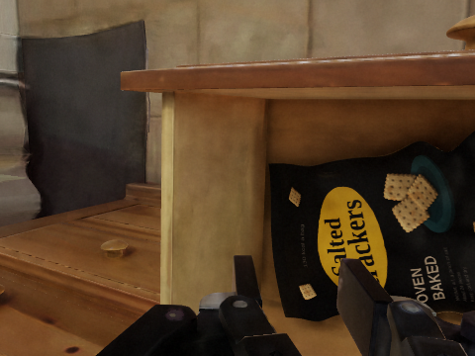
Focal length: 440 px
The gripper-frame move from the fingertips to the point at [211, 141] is 3.6 cm left, 3.5 cm up and 14.4 cm forward.
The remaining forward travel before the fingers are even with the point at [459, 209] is 10.5 cm.
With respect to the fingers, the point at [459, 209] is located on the right.
